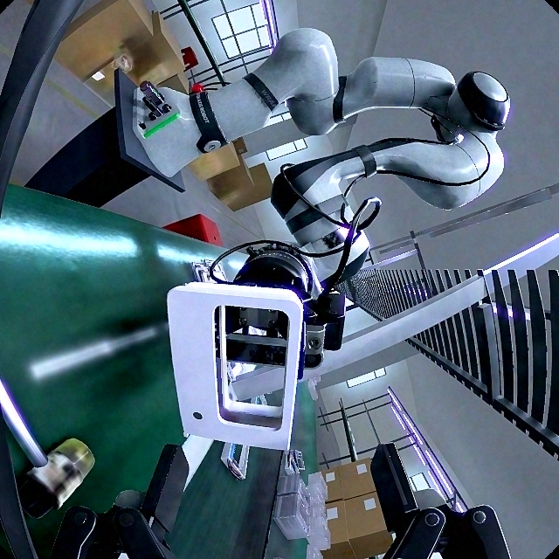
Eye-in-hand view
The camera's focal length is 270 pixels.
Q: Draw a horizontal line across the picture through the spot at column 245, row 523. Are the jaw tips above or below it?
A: above
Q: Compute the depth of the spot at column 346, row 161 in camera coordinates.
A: 0.345 meters
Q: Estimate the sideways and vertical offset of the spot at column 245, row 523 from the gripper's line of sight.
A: left 0.055 meters, down 0.366 meters
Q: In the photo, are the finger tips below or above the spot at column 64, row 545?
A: above
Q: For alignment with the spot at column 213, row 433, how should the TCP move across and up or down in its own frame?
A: left 0.039 meters, down 0.022 meters
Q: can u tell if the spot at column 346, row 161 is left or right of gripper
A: right
